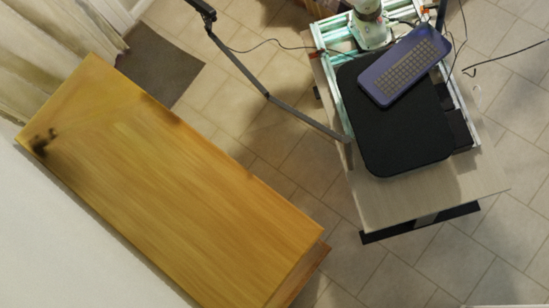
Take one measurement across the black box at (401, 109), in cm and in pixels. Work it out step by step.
Real size ≈ 35.6 cm
Edges: (352, 127), (438, 97)
Size in the image = sqrt((438 - 352)^2 + (127 - 97)^2) = 91 px
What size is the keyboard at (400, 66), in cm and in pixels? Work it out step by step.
Real size ≈ 38.4 cm
Edges: (368, 94), (440, 33)
Size in the image = sqrt((440 - 368)^2 + (94 - 33)^2) = 94 px
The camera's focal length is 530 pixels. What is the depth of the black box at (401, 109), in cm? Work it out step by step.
Depth = focal length * real size / size in the image = 530 * 35.6 / 91 = 207.3 cm
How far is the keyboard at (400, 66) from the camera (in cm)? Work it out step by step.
Depth = focal length * real size / size in the image = 530 * 38.4 / 94 = 216.5 cm
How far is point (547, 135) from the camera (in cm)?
288.6
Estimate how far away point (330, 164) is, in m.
3.04
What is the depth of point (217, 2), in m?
3.45
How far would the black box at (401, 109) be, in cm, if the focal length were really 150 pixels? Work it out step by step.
Depth = focal length * real size / size in the image = 150 * 35.6 / 91 = 58.7 cm
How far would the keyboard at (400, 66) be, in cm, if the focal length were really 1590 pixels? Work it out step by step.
Depth = focal length * real size / size in the image = 1590 * 38.4 / 94 = 649.5 cm
